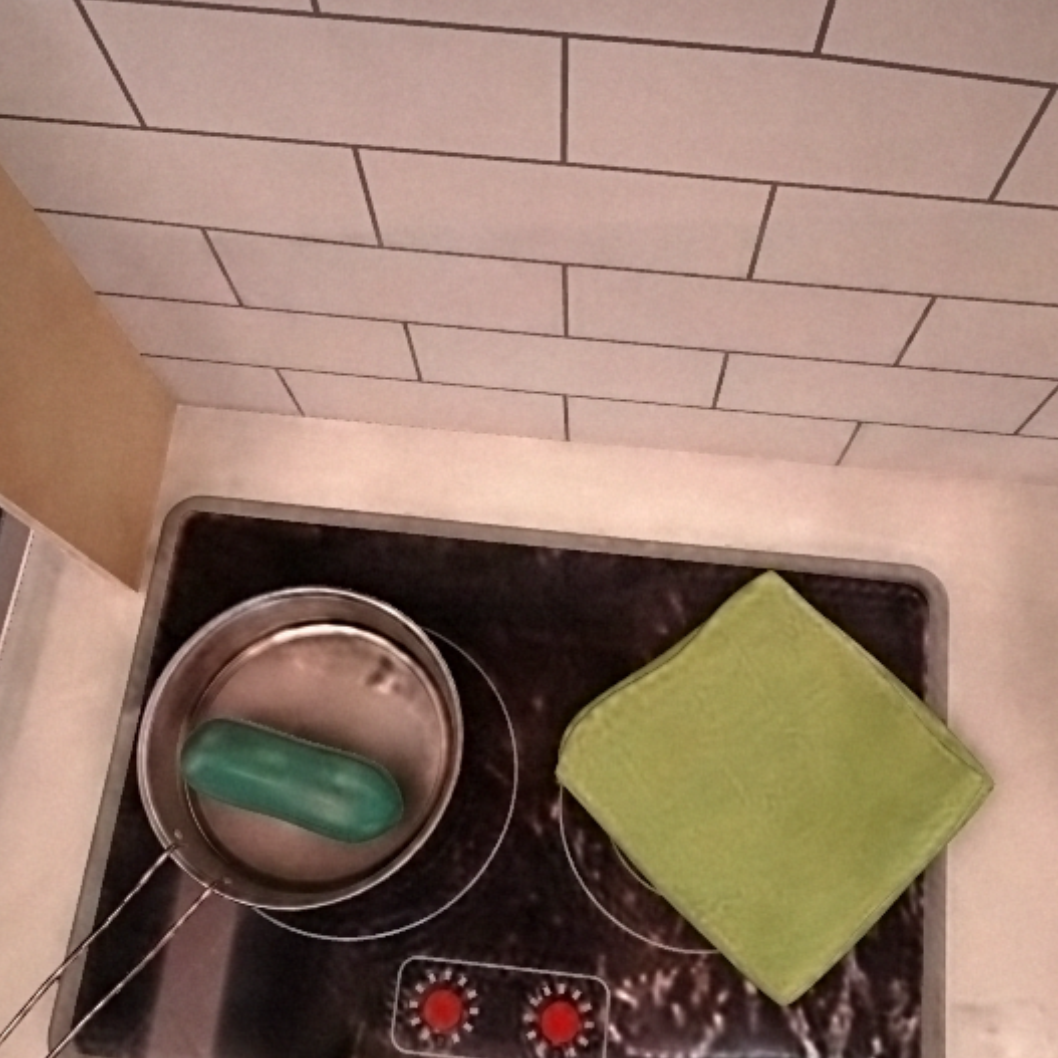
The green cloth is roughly 107mm across.
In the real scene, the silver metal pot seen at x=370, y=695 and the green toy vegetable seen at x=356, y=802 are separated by 47mm, point to point.
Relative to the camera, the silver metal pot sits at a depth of 357mm.
